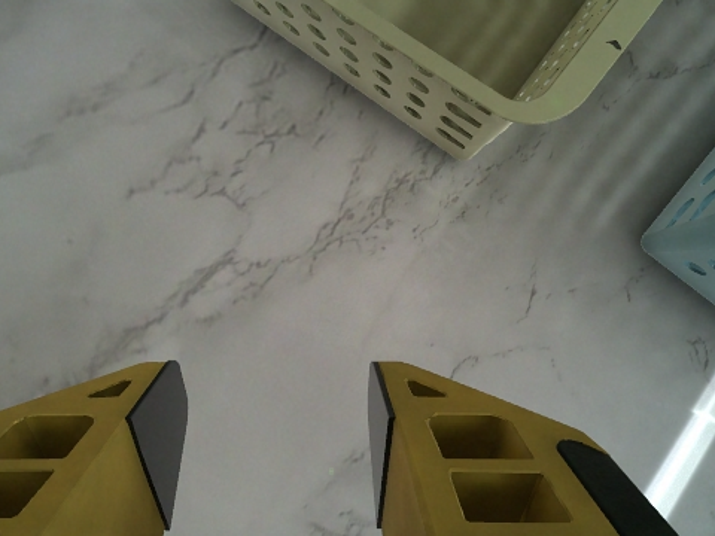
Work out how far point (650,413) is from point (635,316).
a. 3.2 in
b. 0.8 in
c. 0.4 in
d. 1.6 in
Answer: d
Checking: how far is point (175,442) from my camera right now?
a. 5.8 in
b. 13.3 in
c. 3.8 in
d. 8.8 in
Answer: c
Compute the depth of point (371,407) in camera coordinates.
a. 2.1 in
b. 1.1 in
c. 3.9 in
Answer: c
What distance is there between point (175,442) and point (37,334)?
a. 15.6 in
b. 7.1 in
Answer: b
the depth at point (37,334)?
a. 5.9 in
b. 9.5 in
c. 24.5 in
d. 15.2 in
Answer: b
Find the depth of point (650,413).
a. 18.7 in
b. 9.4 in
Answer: b
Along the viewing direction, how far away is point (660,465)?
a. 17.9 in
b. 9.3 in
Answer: b
